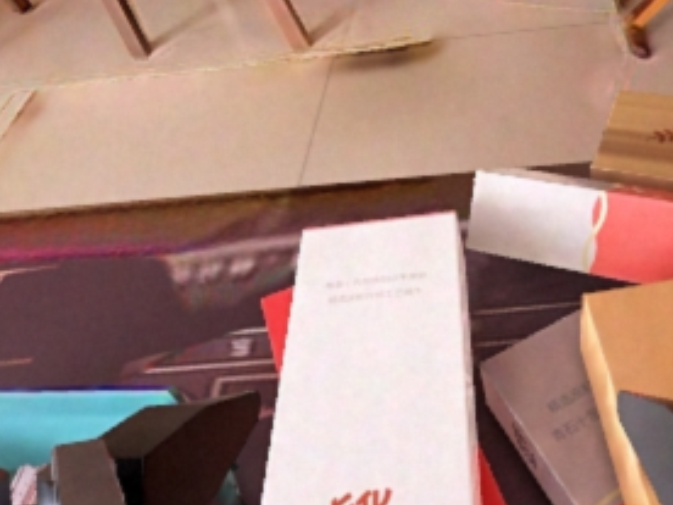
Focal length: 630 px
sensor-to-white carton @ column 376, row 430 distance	0.277 m
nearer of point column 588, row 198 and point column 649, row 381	point column 649, row 381
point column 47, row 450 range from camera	0.407 m
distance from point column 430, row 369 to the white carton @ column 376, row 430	0.037 m
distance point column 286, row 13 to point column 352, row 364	1.384 m
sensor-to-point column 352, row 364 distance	0.303 m
